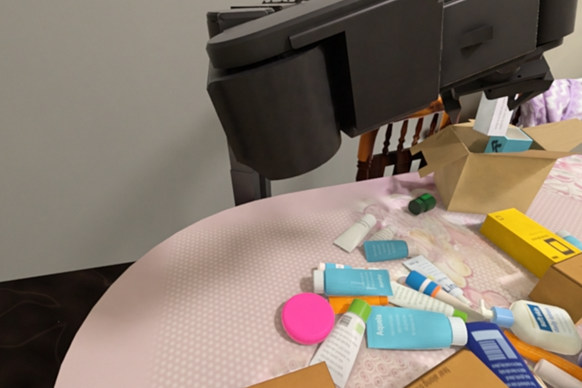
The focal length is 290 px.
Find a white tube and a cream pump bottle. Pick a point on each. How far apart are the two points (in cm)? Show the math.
White tube: at (342, 361), depth ≈ 50.1 cm
Cream pump bottle: at (542, 331), depth ≈ 50.8 cm
Offset across the image ≈ 35.4 cm
Depth offset = 50.8 - 50.1 = 0.7 cm
Total distance = √(offset across the image² + depth offset²) = √(35.4² + 0.7²) = 35.4 cm
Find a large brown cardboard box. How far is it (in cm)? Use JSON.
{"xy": [467, 188], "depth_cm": 80.0}
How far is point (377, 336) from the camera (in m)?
0.539
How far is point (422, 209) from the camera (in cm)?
81.9
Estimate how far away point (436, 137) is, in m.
0.902
